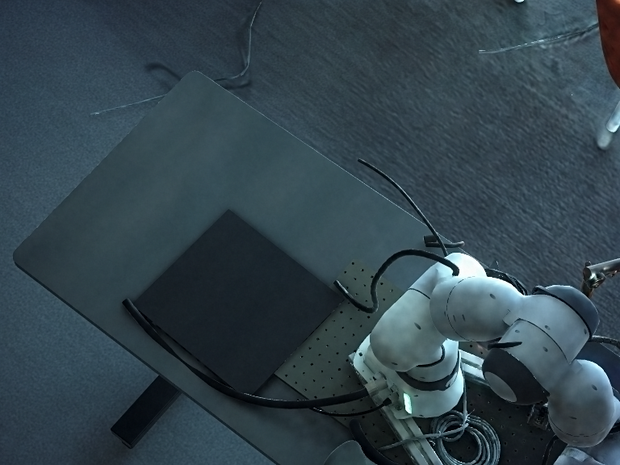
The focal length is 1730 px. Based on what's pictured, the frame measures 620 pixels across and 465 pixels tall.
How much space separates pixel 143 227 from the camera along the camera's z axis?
144.34 inches

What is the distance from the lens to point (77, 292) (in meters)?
3.601

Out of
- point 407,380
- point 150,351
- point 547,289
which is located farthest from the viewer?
point 150,351

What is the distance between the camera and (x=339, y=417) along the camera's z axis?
11.261 ft

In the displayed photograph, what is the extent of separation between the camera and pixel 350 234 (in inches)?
143.17

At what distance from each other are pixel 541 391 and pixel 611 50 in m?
1.586

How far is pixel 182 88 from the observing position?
382.4 cm

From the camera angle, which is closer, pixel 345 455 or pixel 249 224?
pixel 345 455

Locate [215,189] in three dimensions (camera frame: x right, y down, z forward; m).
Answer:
(-0.203, -0.092, 3.702)

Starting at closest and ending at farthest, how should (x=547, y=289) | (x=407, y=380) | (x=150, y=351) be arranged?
(x=547, y=289) < (x=407, y=380) < (x=150, y=351)

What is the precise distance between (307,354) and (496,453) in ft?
1.411

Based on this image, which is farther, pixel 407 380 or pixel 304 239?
pixel 304 239

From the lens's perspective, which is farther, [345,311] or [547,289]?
[345,311]

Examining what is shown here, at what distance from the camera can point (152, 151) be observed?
12.310ft

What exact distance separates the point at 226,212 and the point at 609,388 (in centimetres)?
110.6

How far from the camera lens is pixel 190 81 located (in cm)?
383.1

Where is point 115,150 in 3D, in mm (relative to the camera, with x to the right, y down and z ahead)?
(-421, -178, 3757)

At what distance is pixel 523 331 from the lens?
2794 mm

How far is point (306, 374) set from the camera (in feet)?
11.415

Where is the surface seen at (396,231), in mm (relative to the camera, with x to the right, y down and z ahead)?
(182, -3, 3635)

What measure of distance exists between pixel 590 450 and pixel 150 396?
1.522 metres

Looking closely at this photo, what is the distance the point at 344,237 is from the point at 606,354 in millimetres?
594

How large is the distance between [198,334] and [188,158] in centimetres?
42.5
